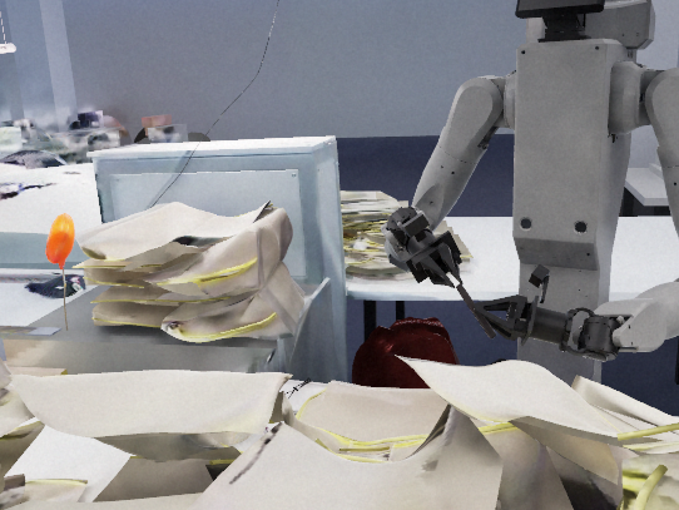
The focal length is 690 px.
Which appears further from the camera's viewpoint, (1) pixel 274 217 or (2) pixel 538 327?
(1) pixel 274 217

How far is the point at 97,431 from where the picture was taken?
2.835 feet

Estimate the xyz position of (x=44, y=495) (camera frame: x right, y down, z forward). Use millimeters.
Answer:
(-473, 386, 1105)

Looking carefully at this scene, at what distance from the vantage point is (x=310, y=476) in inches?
27.98

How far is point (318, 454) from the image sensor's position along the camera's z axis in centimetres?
77.7

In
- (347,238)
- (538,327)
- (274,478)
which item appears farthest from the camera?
(347,238)

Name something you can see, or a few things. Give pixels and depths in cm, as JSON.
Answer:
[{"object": "orange rounded bulb", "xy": [62, 251], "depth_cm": 146.7}]

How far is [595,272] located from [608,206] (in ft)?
0.507

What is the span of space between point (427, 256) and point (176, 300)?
1.909ft

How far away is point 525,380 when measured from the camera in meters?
0.890

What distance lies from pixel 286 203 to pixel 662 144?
93.1 centimetres

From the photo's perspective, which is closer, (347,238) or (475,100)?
(475,100)

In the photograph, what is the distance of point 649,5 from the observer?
5.016ft

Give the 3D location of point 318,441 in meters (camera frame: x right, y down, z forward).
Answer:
(-0.025, 0.225, 0.830)

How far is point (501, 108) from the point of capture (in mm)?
1630

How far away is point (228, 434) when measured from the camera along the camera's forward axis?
1262mm

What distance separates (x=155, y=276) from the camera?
4.858 feet

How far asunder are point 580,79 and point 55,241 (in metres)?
1.127
